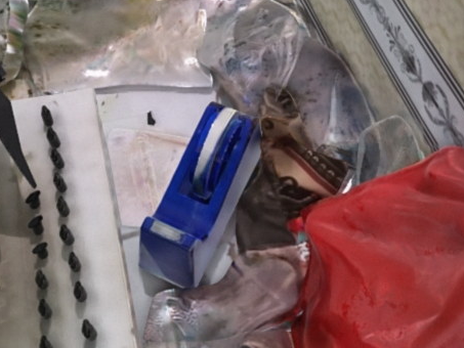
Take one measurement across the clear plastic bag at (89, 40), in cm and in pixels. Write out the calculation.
Real size ≈ 20.5 cm
Edges: (23, 44), (203, 35)
Size in pixels = √((203 - 23)² + (44 - 35)²) = 180 px
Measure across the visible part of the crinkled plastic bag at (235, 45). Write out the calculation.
Real size ≈ 11.5 cm
Edges: (204, 31), (291, 72)
Size in pixels = √((291 - 204)² + (72 - 31)²) = 96 px
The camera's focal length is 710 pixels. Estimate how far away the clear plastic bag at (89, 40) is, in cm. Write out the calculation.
Depth = focal length · real size / size in pixels = 710 · 20.5 / 180 = 80.9 cm
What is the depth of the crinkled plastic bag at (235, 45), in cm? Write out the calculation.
Depth = focal length · real size / size in pixels = 710 · 11.5 / 96 = 85.1 cm
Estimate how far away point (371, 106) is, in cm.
76.0
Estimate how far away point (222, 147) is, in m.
0.67
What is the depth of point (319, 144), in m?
0.75
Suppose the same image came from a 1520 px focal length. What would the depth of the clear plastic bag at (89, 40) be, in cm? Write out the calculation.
Depth = focal length · real size / size in pixels = 1520 · 20.5 / 180 = 173.1 cm
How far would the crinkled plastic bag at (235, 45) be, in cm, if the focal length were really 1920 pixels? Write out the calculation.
Depth = focal length · real size / size in pixels = 1920 · 11.5 / 96 = 230.0 cm
